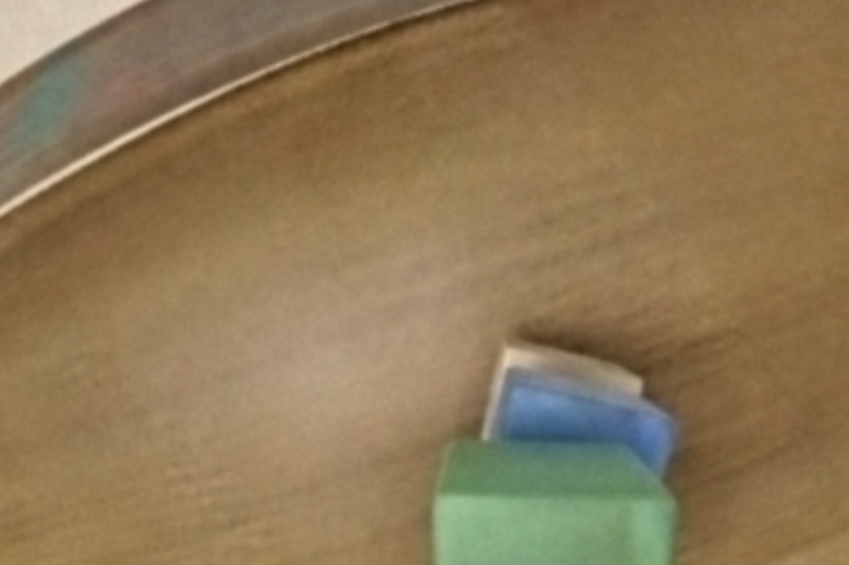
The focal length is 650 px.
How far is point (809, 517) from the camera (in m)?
0.17
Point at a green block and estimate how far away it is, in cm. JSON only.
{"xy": [545, 556], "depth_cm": 7.4}
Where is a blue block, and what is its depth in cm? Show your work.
Location: (561, 405)
Edges: (499, 400), (672, 444)
Span in the image = √((672 - 499)² + (444 - 400)²) = 179 px
Actual span ≈ 3.0 cm
Distance = focal length · actual span / span in the image = 650 · 3.0 / 179 = 10.9 cm
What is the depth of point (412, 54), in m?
0.15
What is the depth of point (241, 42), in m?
0.15
